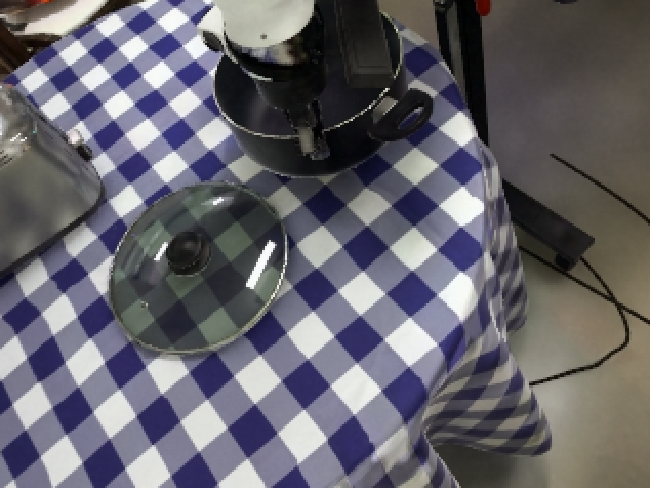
<question>From where the camera sits, does point x=509, y=78 lie nearer than point x=415, y=347? Answer in JSON.</question>
<answer>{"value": false}</answer>
<question>the depth at the glass pot lid at x=232, y=257 in cm? No need to be exact. Answer in JSON.</question>
<answer>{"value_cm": 87}</answer>
<question>distance from camera to point x=11, y=146 in cm? No need to be exact. Answer in JSON.</question>
<answer>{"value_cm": 84}</answer>
<question>point x=382, y=158 or point x=612, y=292 nearer to camera
Answer in JSON.</question>
<answer>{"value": "point x=382, y=158"}</answer>
<question>Estimate how far from the lens point x=433, y=411 is. [cm] No need to be exact. Answer in JSON.</question>
<answer>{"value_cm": 99}</answer>
